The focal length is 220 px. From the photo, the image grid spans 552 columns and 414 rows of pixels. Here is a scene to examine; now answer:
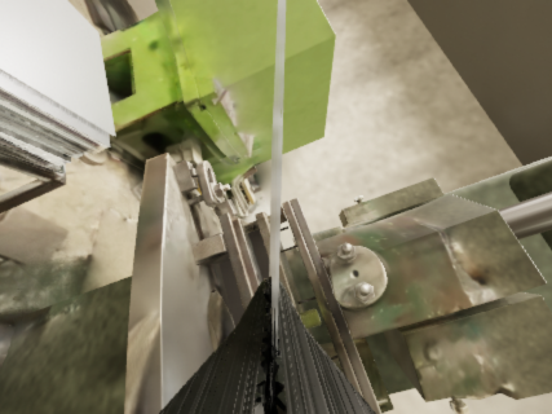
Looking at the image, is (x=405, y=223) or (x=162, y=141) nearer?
(x=405, y=223)

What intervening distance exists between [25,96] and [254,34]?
1134mm

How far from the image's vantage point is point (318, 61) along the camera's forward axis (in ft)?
3.82

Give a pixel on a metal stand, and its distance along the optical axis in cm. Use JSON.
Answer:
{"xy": [49, 177], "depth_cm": 45.5}

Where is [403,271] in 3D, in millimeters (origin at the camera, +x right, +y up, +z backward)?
(245, -122, -431)

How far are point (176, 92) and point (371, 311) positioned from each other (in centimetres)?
141.0

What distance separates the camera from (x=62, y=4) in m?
0.45

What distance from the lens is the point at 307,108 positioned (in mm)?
1509

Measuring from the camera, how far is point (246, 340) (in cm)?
5.0

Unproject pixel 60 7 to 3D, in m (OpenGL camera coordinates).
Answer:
(-0.468, 0.434, -0.444)

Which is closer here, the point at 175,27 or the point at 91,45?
the point at 91,45

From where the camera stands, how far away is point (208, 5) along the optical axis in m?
1.22

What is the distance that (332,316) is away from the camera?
457 millimetres

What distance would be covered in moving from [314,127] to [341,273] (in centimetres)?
157.6

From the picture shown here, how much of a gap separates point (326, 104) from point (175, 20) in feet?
3.48

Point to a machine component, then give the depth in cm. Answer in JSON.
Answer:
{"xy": [352, 269], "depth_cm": 43.8}

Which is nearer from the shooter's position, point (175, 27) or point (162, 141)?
point (175, 27)

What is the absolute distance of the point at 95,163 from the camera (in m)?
1.34

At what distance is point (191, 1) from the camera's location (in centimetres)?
124.7
